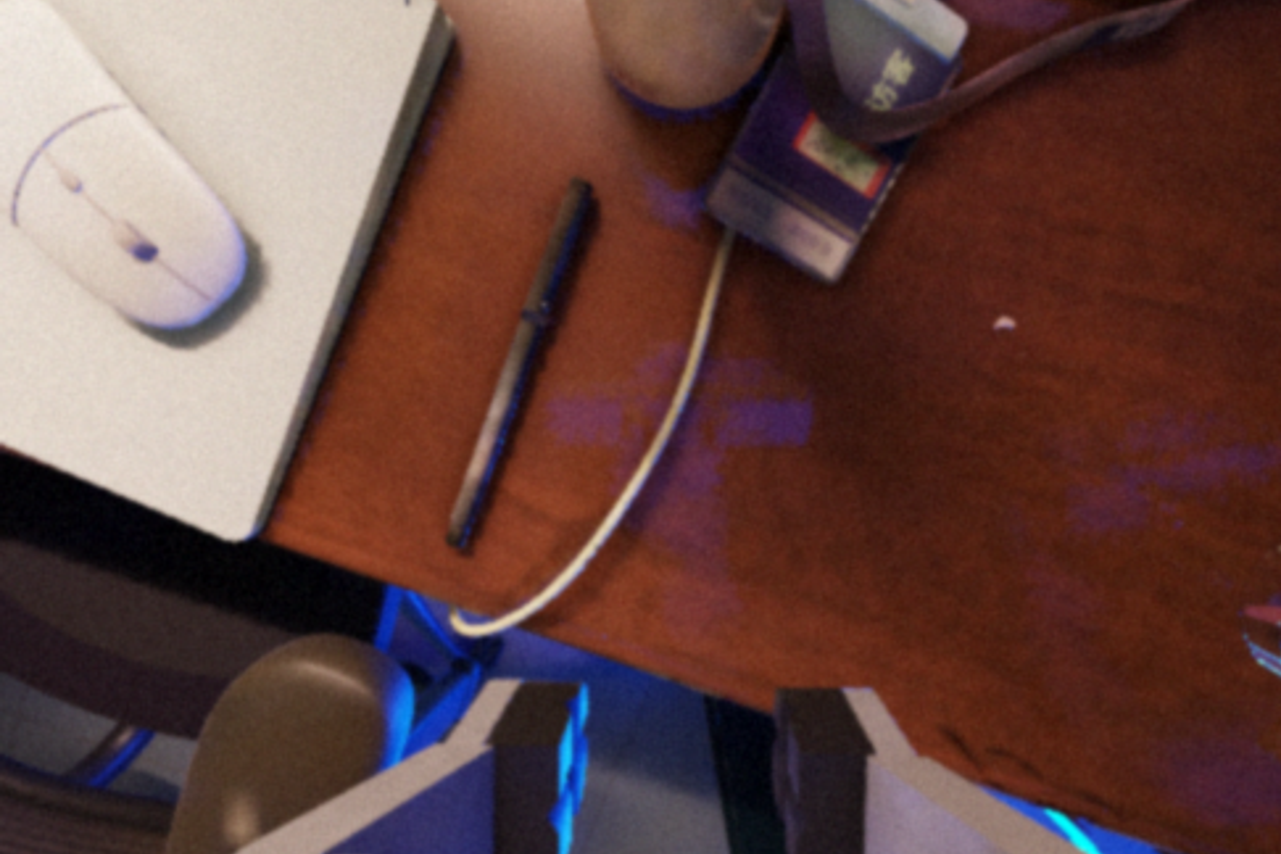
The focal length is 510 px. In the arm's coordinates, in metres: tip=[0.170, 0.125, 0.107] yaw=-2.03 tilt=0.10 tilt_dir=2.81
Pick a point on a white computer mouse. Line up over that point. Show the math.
White computer mouse: at (85, 188)
Going straight down, the gripper lands at: (678, 494)
Gap right in the picture ≈ -0.188 m
Gap up in the picture ≈ 0.107 m
Picture right, in the arm's axes = (cos(yaw), sin(yaw)) = (cos(-2.03), sin(-2.03)) = (-0.443, -0.896)
Picture up, in the arm's axes = (-sin(yaw), cos(yaw)) = (0.896, -0.443)
Move = gap right × picture right + gap up × picture up = -0.188 × (-0.443, -0.896) + 0.107 × (0.896, -0.443) = (0.179, 0.121) m
Goal = tip + move = (0.170, 0.125) + (0.179, 0.121) = (0.349, 0.246) m
Distance to move = √(0.179² + 0.121²) = 0.216 m
Lined up already (within 0.02 m)? 0.216 ≥ 0.02, so no
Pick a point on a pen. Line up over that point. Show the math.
Pen: at (578, 199)
Going straight down, the gripper lands at: (678, 494)
Gap right in the picture ≈ -0.036 m
Gap up in the picture ≈ 0.112 m
Picture right, in the arm's axes = (cos(yaw), sin(yaw)) = (cos(-2.03), sin(-2.03)) = (-0.443, -0.896)
Picture up, in the arm's axes = (-sin(yaw), cos(yaw)) = (0.896, -0.443)
Move = gap right × picture right + gap up × picture up = -0.036 × (-0.443, -0.896) + 0.112 × (0.896, -0.443) = (0.116, -0.017) m
Goal = tip + move = (0.170, 0.125) + (0.116, -0.017) = (0.286, 0.108) m
Distance to move = √(0.116² + (-0.017)²) = 0.117 m
Lined up already (within 0.02 m)? 0.117 ≥ 0.02, so no
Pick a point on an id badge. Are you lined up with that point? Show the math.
Id badge: at (794, 206)
Going straight down, the gripper lands at: (678, 494)
Gap right in the picture ≈ 0.042 m
Gap up in the picture ≈ 0.110 m
Picture right, in the arm's axes = (cos(yaw), sin(yaw)) = (cos(-2.03), sin(-2.03)) = (-0.443, -0.896)
Picture up, in the arm's axes = (-sin(yaw), cos(yaw)) = (0.896, -0.443)
Move = gap right × picture right + gap up × picture up = 0.042 × (-0.443, -0.896) + 0.110 × (0.896, -0.443) = (0.080, -0.086) m
Goal = tip + move = (0.170, 0.125) + (0.080, -0.086) = (0.250, 0.039) m
Distance to move = √(0.080² + (-0.086)²) = 0.117 m
Lined up (within 0.02 m)? 0.117 ≥ 0.02, so no
